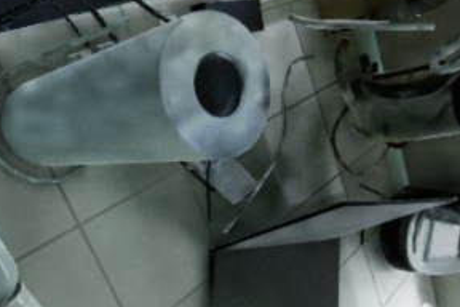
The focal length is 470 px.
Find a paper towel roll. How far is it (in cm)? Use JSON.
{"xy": [208, 107], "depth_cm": 31.7}
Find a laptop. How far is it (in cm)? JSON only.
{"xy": [253, 306], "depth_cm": 66.7}
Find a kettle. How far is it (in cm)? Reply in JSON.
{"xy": [438, 109], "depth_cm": 74.5}
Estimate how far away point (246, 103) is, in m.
0.298
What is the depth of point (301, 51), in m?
0.774
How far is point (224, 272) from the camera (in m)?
0.631
